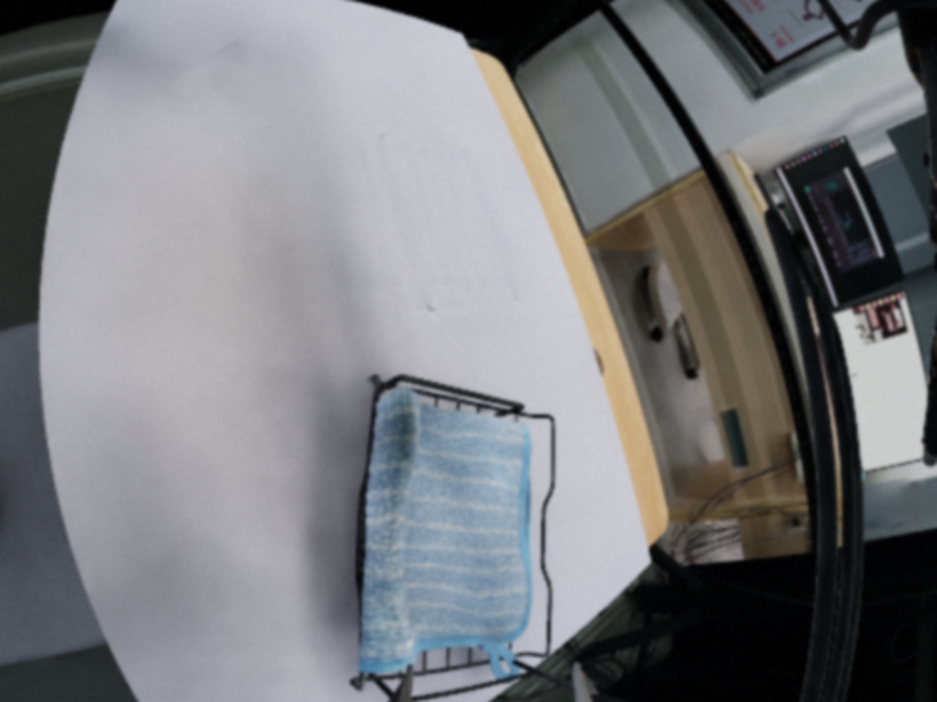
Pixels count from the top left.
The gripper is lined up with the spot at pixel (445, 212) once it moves 1 in to the left and 6 in up.
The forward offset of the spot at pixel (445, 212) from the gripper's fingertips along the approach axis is 14 in.
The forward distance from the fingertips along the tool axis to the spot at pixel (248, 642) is 4 in.
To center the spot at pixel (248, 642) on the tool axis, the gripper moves 6 in to the left and 5 in down.
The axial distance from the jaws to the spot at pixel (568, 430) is 13 in.
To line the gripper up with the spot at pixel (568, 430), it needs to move 3 in to the right.
